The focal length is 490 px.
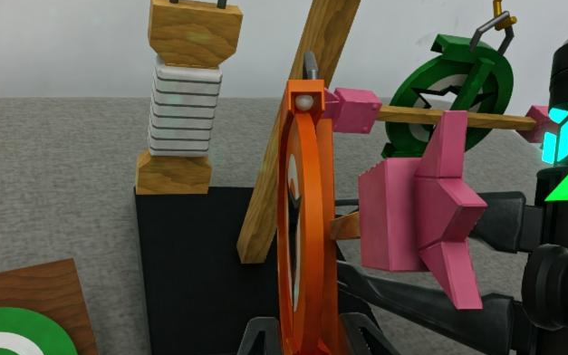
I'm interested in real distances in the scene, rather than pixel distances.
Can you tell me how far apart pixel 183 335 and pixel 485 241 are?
145 millimetres

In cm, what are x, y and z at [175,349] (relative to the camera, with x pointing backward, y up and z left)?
(-22.7, -8.0, 5.1)

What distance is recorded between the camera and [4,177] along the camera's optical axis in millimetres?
313

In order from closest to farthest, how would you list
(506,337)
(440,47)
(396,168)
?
(396,168)
(506,337)
(440,47)

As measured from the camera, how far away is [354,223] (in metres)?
0.10

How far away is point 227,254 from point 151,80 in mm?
436

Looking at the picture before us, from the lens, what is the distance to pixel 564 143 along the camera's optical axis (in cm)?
16.8

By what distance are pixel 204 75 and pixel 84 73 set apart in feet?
1.65

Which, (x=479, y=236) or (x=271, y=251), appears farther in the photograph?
(x=271, y=251)

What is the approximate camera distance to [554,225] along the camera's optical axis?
162mm

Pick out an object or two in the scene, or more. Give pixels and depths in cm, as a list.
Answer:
- reel (216, 33): 16.3 cm
- holed orange disc (304, 215): 9.9 cm

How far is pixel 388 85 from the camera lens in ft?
2.79

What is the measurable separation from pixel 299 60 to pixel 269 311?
0.431ft

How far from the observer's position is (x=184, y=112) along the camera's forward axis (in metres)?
0.18

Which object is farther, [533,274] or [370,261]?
[533,274]

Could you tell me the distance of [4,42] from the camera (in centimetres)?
54.2

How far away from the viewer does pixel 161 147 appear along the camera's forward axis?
0.18m

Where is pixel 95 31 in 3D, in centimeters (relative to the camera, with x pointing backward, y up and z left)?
(-57.9, 17.9, 23.1)
